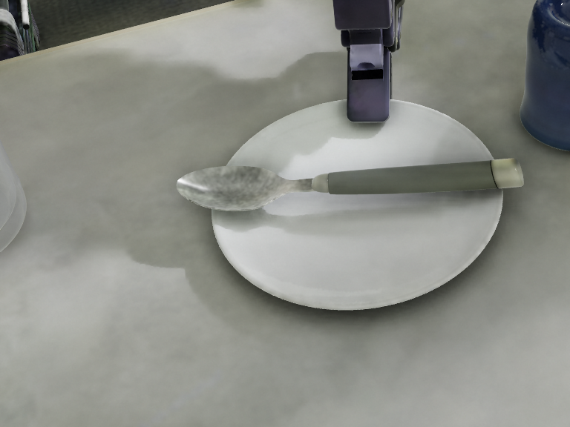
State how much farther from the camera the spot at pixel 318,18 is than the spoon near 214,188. Estimated 13.3 centimeters.
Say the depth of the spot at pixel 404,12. 58.3 centimeters or so.
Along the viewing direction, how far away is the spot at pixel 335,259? About 43.1 centimeters.
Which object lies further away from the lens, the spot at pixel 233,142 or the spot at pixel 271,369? Farther: the spot at pixel 233,142
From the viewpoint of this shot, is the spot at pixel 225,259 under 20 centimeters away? No
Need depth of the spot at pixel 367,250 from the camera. Roughly 43.2 centimeters from the viewpoint.
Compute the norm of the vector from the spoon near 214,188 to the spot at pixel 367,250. Around 8.4 centimeters, point to point.
